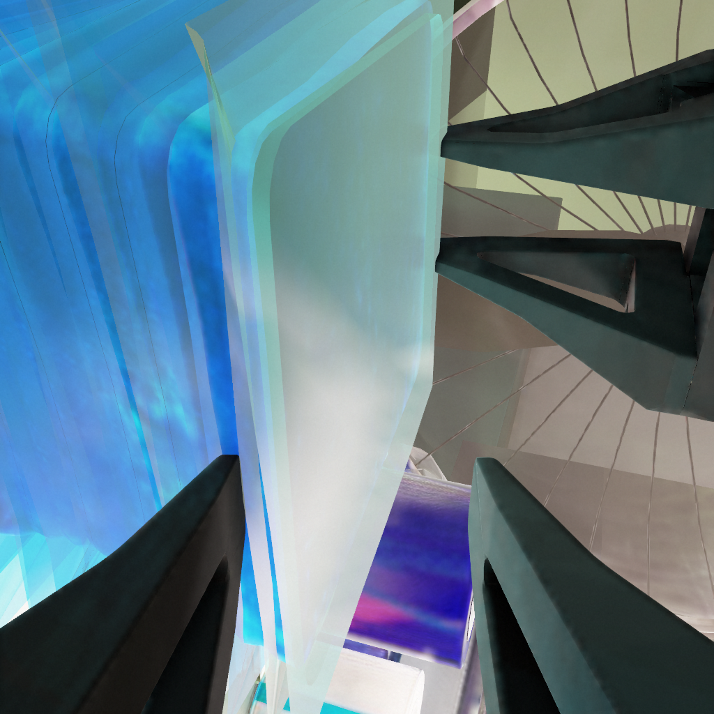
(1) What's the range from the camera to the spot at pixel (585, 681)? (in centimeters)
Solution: 6.2
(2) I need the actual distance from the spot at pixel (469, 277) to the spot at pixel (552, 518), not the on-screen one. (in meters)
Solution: 0.130
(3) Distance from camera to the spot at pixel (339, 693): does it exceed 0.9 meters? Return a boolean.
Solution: False
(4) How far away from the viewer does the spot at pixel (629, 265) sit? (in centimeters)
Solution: 22.7
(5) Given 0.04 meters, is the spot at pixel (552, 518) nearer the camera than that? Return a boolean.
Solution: False
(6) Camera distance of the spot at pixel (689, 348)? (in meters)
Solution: 0.184
